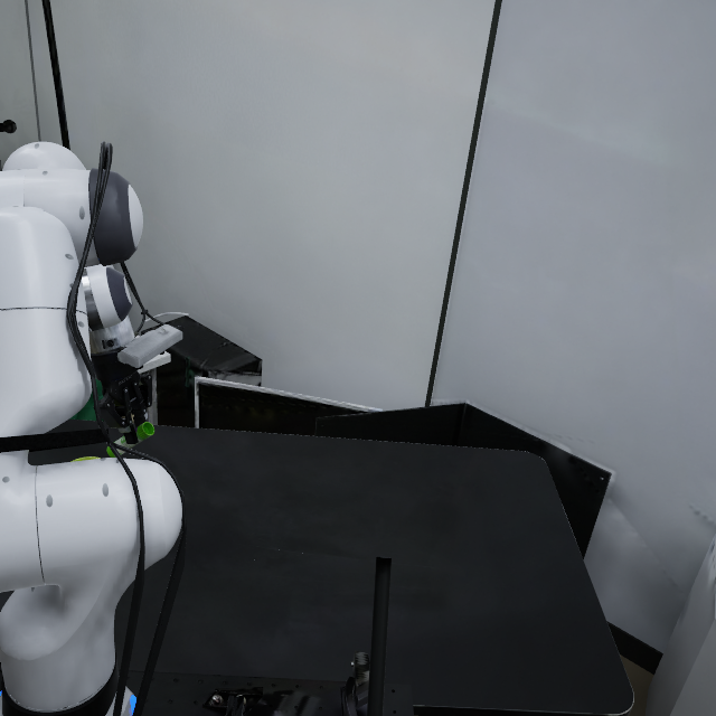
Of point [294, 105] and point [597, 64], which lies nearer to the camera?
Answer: point [597, 64]
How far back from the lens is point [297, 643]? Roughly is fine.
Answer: roughly 1.3m
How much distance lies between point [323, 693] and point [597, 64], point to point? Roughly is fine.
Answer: roughly 1.4m
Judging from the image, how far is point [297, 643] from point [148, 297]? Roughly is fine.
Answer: roughly 2.1m
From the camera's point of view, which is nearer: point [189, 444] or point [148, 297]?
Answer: point [189, 444]
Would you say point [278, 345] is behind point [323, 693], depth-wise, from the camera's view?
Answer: yes
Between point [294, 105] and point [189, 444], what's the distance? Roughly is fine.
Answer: roughly 1.1m
